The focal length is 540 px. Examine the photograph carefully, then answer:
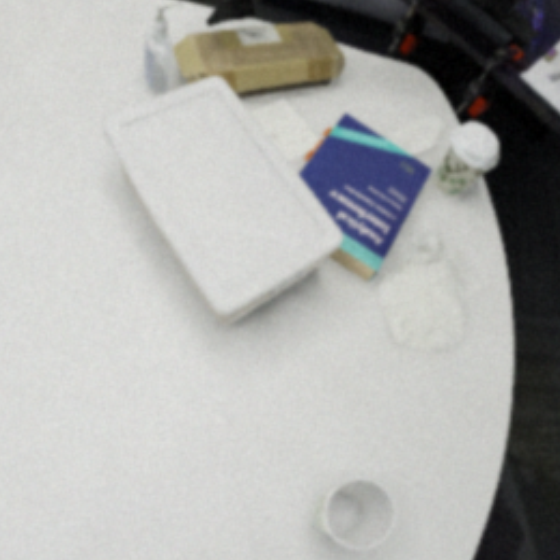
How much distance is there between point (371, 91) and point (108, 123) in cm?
53.3

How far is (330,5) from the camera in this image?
200.7 cm

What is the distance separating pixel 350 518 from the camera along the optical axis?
682mm

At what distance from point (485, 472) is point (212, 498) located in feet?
1.33

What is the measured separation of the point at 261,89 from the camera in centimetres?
92.2

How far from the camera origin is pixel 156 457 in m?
0.68

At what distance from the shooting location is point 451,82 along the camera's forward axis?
3.755 ft

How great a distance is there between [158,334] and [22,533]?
0.33 meters

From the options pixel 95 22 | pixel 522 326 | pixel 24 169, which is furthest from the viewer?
pixel 522 326

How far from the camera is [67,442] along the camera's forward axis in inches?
25.93

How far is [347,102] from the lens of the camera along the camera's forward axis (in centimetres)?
97.5

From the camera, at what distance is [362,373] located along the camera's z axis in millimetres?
776

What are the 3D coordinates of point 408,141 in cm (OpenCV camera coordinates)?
(23.7, -26.0, 96.6)

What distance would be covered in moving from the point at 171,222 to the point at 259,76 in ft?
1.21

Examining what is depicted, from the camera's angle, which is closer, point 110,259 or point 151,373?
point 151,373

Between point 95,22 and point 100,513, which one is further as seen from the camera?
point 95,22

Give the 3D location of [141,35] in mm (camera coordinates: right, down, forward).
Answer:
(-280, -454, 939)
